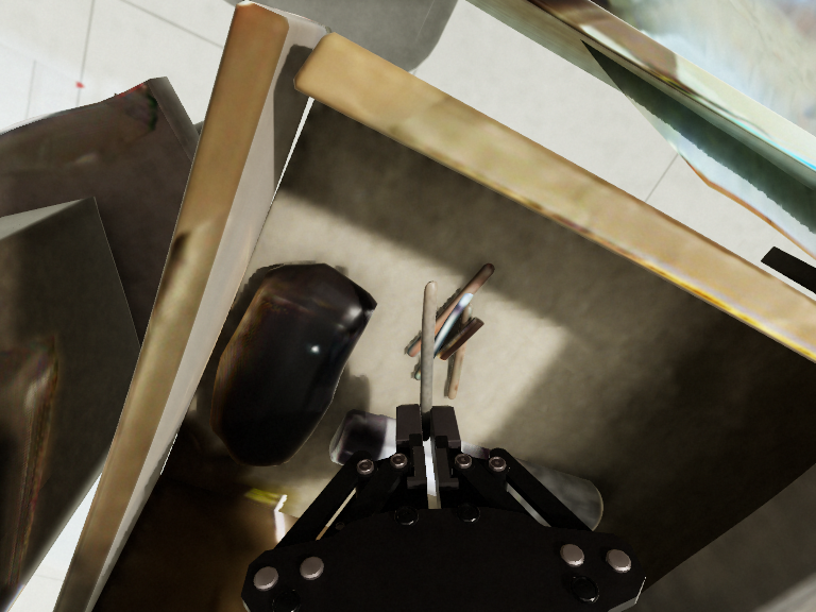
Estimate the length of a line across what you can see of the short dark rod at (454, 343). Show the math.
Physical size ≈ 2.4 cm
Endpoints: (439, 358), (480, 319)
Size in pixels = √((480 − 439)² + (358 − 319)²) = 57 px
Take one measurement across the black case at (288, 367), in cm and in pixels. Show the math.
Physical size ≈ 4.6 cm
Endpoints: (231, 336), (334, 392)
Size in pixels = √((334 − 231)² + (392 − 336)²) = 117 px
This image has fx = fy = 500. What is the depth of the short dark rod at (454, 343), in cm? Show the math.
Distance = focal length × physical size ÷ size in pixels = 500 × 2.4 ÷ 57 = 21.1 cm
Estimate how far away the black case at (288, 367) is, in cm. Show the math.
Distance = focal length × physical size ÷ size in pixels = 500 × 4.6 ÷ 117 = 19.7 cm
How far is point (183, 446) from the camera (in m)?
0.238
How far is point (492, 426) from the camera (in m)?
0.237
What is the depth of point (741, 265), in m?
0.104
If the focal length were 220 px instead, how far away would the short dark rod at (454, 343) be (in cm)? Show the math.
Distance = focal length × physical size ÷ size in pixels = 220 × 2.4 ÷ 57 = 9.3 cm
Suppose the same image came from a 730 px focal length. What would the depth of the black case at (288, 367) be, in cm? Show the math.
Distance = focal length × physical size ÷ size in pixels = 730 × 4.6 ÷ 117 = 28.7 cm
